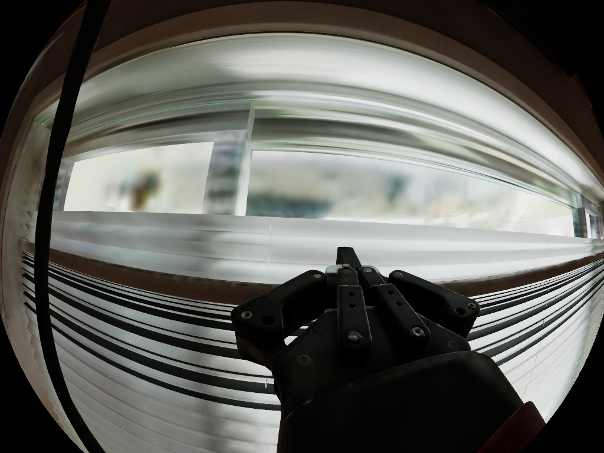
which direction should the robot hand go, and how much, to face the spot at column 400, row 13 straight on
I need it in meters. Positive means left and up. (-0.099, +0.303)
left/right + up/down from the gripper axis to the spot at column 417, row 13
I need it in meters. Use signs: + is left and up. (-0.136, +0.326)
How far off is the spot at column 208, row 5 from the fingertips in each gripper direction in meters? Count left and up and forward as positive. (+0.163, +0.314, +0.088)
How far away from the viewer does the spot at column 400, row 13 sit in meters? 0.171
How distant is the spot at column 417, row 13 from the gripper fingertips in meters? 0.371
